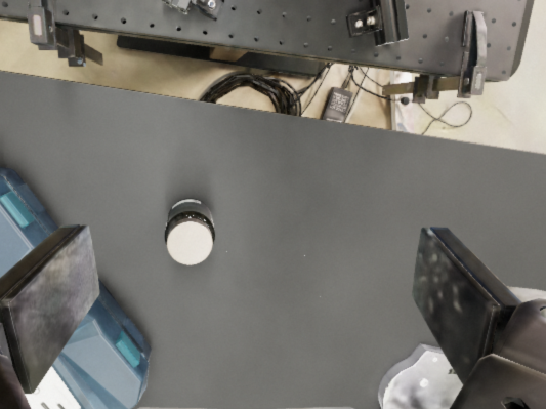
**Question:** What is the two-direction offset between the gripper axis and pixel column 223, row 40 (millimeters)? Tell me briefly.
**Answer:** Roughly 44 mm to the left and 55 mm up.

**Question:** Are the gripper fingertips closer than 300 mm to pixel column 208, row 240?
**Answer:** nope

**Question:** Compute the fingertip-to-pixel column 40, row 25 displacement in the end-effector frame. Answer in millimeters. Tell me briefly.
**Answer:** Move the gripper 224 mm to the left, 69 mm up and 360 mm forward.

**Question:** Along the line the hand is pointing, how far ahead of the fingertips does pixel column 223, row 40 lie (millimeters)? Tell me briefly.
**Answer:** About 422 mm along the axis.

